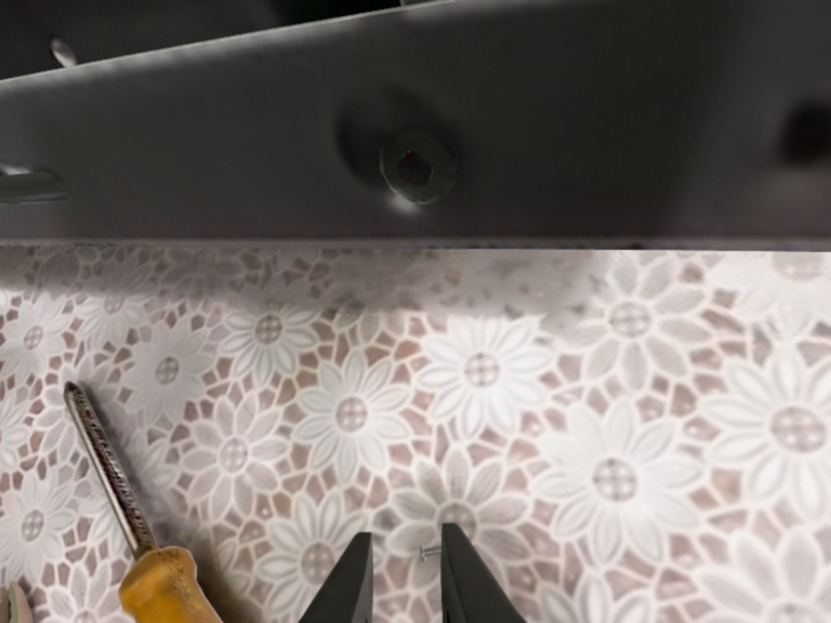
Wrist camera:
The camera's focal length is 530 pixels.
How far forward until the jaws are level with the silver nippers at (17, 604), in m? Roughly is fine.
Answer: Approximately 0.03 meters.
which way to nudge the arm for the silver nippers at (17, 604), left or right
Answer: My answer: left.
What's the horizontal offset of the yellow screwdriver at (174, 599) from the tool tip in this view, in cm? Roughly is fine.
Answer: That's 6 centimeters left.
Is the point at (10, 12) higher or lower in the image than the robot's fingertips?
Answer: The point at (10, 12) is higher in the image.
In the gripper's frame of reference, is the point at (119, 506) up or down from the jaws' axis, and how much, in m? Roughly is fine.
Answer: It's 0.02 meters down in the gripper's frame.
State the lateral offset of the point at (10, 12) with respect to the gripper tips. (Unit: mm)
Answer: From here, 59 millimeters left.
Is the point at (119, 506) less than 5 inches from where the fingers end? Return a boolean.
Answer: true
